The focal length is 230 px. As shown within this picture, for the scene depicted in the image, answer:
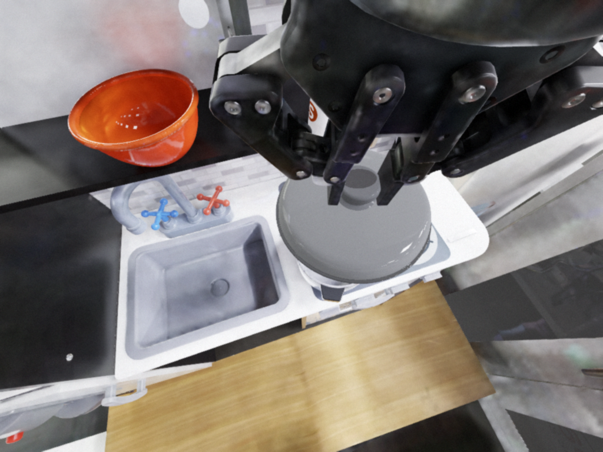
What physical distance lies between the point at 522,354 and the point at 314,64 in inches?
42.49

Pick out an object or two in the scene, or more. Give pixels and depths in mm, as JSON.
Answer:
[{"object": "blue cross tap", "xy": [163, 216], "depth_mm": 396}, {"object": "faucet", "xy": [118, 194], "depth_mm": 277}, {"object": "orange-red bowl", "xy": [132, 133], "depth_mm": 251}, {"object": "sink basin", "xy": [161, 299], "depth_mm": 440}, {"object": "red cross-shaped tap knob", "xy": [226, 203], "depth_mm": 396}]

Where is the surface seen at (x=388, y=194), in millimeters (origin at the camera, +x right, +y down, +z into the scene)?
(54, -20, 145)

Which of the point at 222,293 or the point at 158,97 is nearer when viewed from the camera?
the point at 158,97

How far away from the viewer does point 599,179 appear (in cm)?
47.7

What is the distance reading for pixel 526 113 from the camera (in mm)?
96

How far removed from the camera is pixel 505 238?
0.701 m

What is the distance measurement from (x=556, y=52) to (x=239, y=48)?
9.0cm

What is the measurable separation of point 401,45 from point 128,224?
35.3 cm

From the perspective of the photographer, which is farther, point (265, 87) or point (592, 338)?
point (592, 338)

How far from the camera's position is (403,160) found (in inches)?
4.78

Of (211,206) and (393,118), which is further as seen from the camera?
(211,206)

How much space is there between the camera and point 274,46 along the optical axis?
0.068m

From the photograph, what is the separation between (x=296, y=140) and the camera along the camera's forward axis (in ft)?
0.384

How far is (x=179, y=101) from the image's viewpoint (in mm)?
250

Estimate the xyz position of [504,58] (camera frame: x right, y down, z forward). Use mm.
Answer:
(55, -45, 63)

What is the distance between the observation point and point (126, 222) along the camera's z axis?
30.0cm

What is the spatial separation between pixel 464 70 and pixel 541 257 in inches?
32.44
